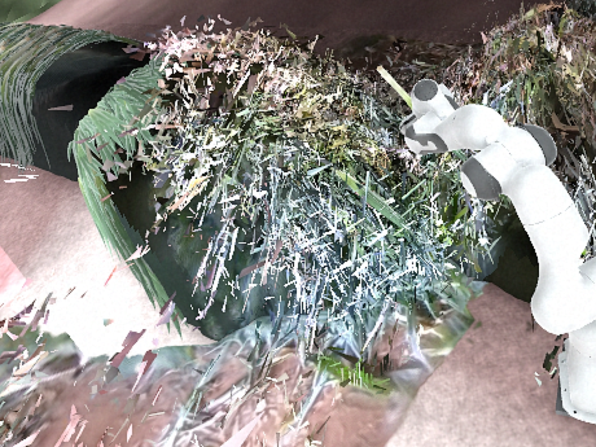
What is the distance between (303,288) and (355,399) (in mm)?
394

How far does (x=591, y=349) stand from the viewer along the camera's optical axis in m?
1.127

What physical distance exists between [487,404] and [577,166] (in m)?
0.723

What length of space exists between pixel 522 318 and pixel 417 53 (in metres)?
1.853

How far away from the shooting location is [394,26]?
10.381ft

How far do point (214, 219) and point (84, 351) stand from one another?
94.7 cm

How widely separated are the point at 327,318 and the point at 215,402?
1.611ft

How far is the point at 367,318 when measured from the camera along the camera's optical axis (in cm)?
173.7

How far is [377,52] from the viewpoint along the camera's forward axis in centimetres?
310.0

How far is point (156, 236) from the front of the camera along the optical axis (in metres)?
2.033

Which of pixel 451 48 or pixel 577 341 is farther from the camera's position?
pixel 451 48

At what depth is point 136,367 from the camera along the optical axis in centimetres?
213.7

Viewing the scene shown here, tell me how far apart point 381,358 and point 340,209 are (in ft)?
1.683

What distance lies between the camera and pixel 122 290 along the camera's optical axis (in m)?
2.527

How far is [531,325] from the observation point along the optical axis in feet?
4.836

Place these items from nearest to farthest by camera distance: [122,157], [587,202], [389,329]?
[587,202], [389,329], [122,157]

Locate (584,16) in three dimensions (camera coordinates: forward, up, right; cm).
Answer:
(165.1, 71.1, 98.4)

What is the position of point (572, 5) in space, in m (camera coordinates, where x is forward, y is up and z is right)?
(1.672, 0.756, 0.950)

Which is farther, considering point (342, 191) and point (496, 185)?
point (342, 191)

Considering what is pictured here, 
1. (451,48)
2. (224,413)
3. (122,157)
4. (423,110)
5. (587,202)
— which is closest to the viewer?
(587,202)

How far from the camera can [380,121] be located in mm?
2077

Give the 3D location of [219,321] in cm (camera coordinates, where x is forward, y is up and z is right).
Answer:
(201.2, -37.8, -29.9)

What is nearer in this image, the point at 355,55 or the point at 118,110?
the point at 118,110
